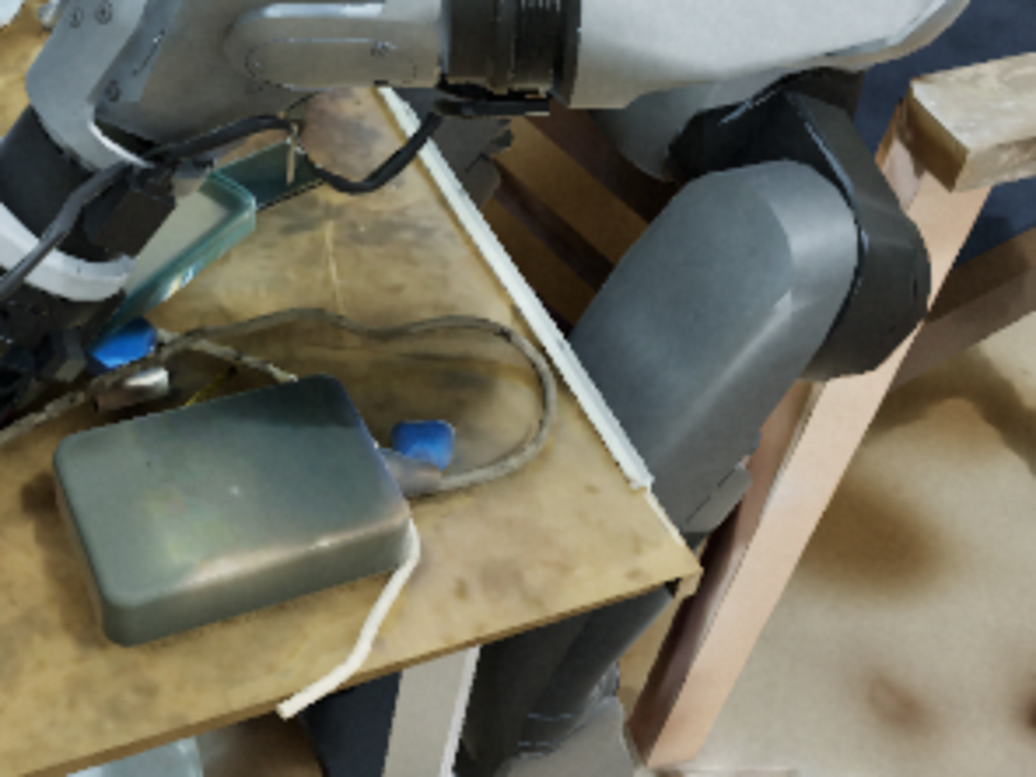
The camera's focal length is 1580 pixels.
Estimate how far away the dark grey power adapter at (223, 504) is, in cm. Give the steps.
Actual size: about 11.3 cm
Opposite edges: (73, 549), (398, 454)
Size in pixels = sqrt((398 - 73)^2 + (549 - 454)^2) = 339 px
Depth = focal length * actual size / size in pixels = 1580 * 11.3 / 339 = 52.7 cm
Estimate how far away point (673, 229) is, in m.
0.696
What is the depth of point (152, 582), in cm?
48.2
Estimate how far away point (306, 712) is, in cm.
125.0
